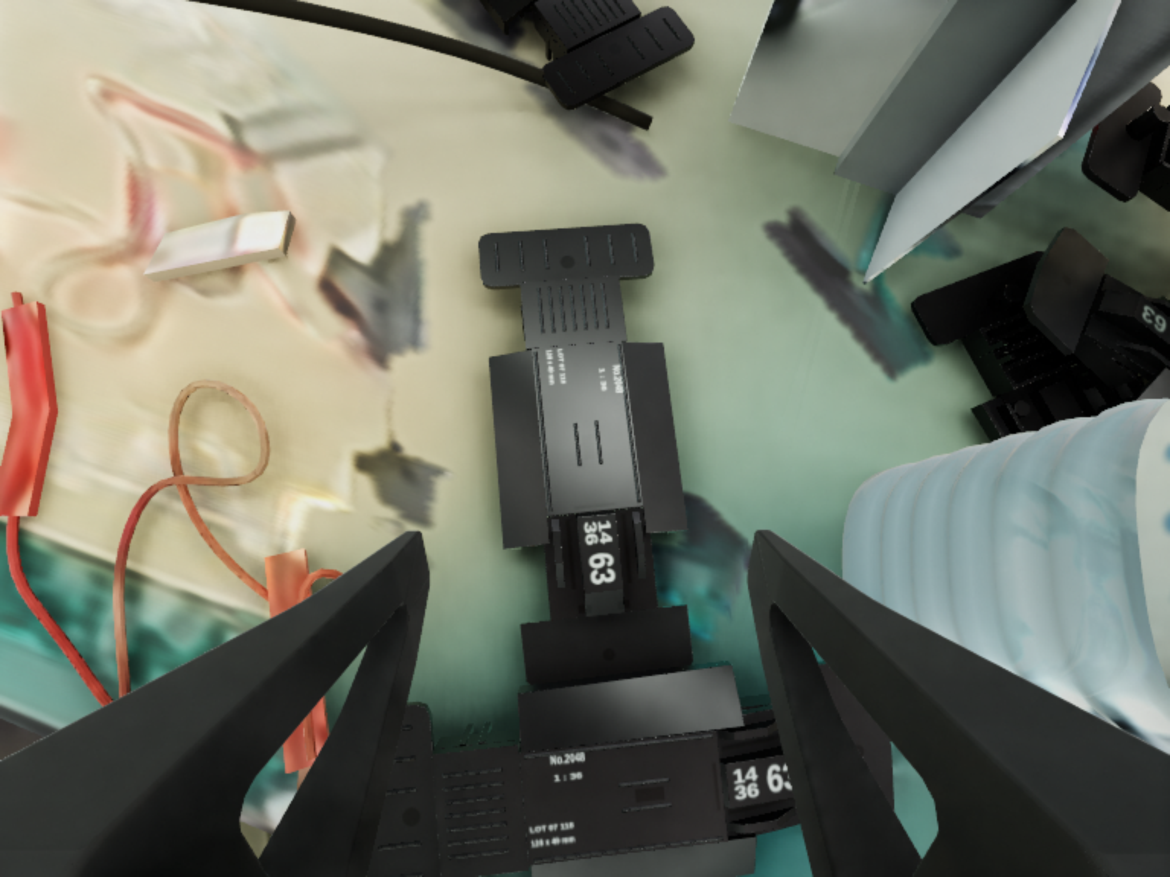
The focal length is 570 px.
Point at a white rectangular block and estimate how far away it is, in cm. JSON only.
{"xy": [255, 238], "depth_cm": 16.9}
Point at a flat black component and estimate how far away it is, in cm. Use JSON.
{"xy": [600, 452], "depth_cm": 15.0}
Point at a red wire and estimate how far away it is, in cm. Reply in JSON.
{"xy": [31, 390], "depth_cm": 15.9}
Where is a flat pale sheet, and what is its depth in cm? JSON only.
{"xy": [1041, 89], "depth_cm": 12.1}
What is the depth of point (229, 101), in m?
0.184
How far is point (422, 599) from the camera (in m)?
0.116
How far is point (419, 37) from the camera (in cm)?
16.6
